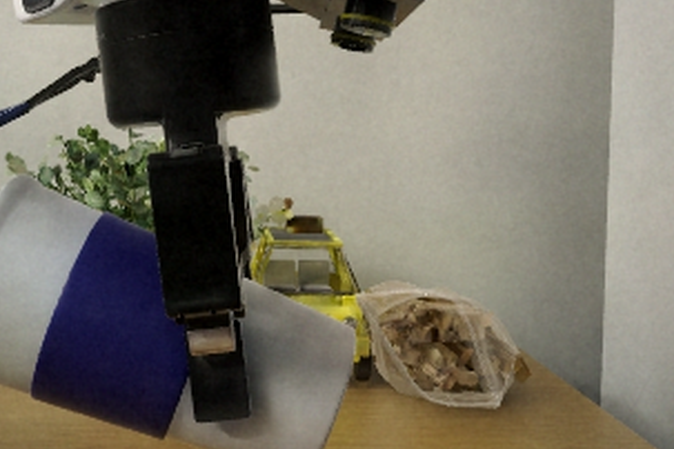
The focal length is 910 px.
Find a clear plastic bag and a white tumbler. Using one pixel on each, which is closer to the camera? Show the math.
Clear plastic bag: at (417, 356), depth ≈ 76.4 cm
White tumbler: at (72, 287), depth ≈ 35.2 cm
Depths: 35.2 < 76.4
Closer: white tumbler
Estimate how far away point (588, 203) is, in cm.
104.8
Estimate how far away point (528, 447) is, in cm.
65.5
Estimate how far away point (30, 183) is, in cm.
38.4
